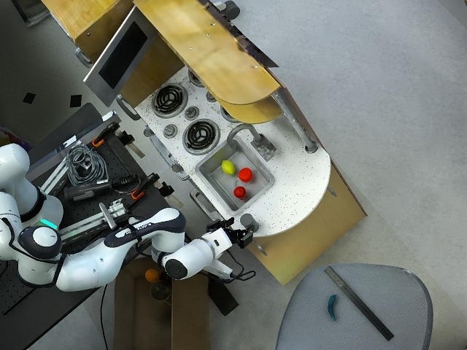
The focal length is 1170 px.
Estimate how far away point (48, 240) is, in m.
3.270
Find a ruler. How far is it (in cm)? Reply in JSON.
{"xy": [368, 312], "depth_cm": 356.4}
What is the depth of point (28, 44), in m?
5.185
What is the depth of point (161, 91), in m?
4.069
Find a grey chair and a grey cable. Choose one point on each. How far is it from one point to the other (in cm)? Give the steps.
Grey chair: at (409, 297), depth ≈ 354.1 cm
Grey cable: at (70, 154), depth ≈ 385.2 cm
Offset across the image ≈ 115.4 cm
Depth offset = 385.2 − 354.1 = 31.1 cm
Straight-line distance = √(offset across the image² + depth offset²) = √(115.4² + 31.1²) = 119.5 cm
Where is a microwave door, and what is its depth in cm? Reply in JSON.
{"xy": [106, 85], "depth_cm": 377.8}
